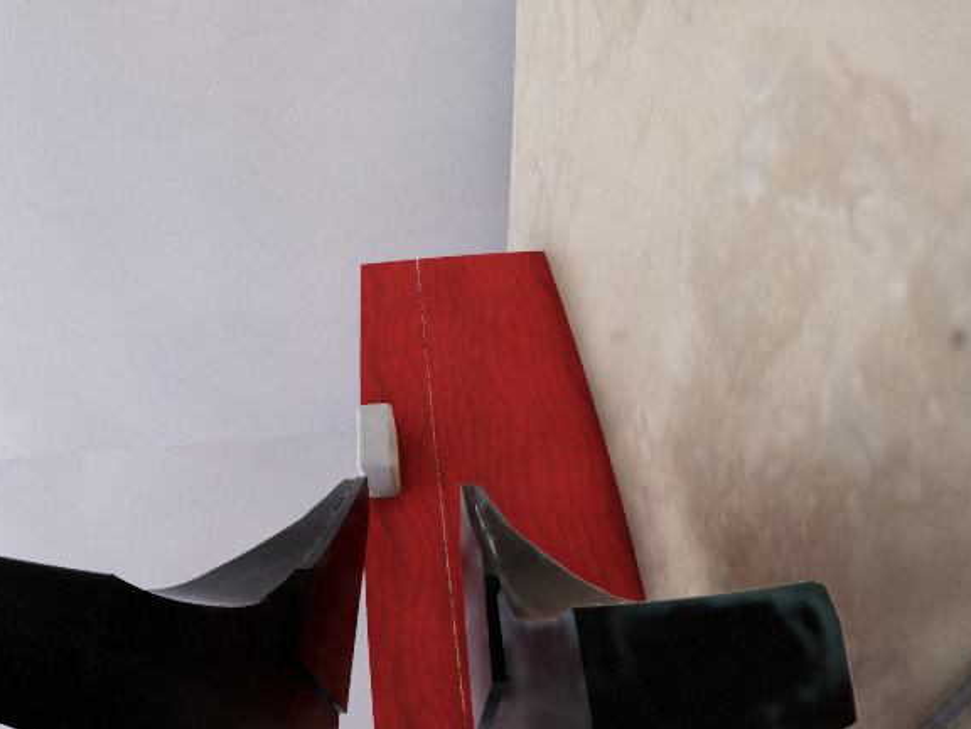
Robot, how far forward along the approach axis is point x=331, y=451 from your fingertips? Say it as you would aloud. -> Twenty-six centimetres.
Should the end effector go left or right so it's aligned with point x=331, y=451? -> Left.
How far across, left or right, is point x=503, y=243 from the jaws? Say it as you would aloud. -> Right by six centimetres.
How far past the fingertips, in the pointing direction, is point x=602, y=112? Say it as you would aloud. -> Ten centimetres.
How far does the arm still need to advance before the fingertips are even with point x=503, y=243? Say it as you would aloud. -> Thirty centimetres.
